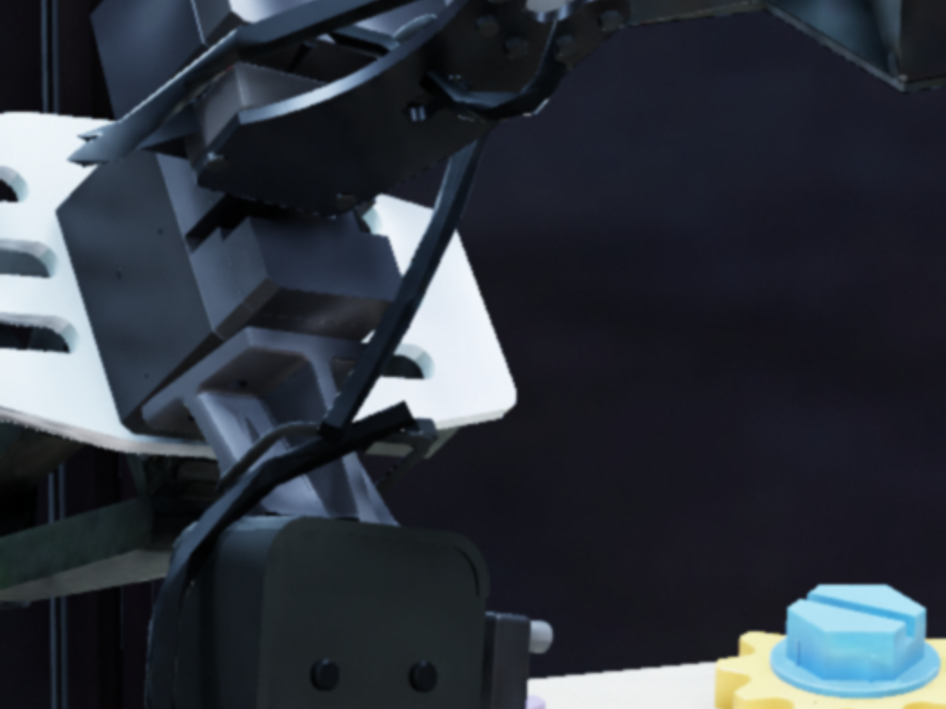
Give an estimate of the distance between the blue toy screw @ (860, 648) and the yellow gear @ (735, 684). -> 0.1 ft
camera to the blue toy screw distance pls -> 4.4 ft
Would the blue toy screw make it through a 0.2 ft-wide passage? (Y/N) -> Y
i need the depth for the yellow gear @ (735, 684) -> 4.5 ft
